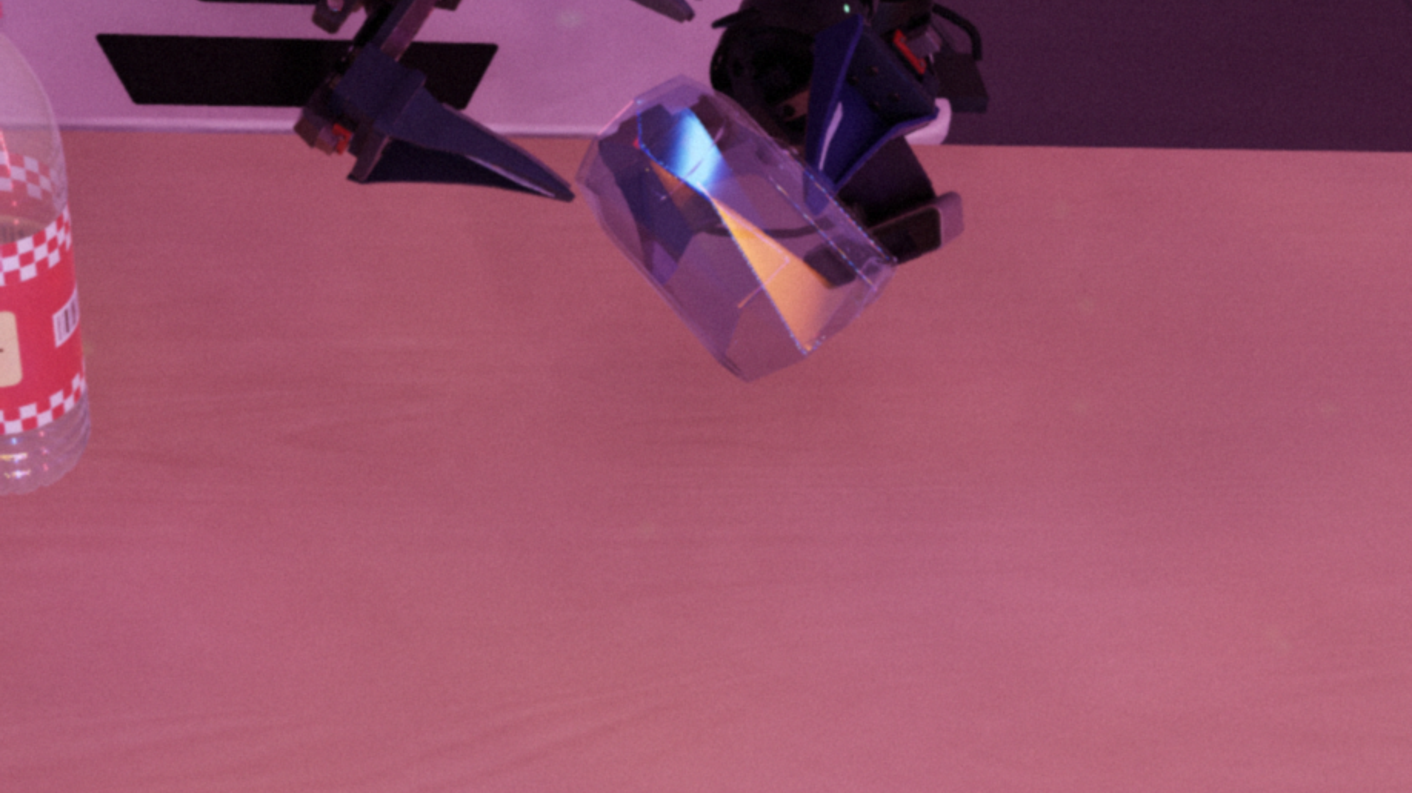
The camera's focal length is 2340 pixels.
**Question:** Exceeds 0.06 m in width: the clear mug @ (657, 197)?
Options: No | Yes
**Answer:** Yes

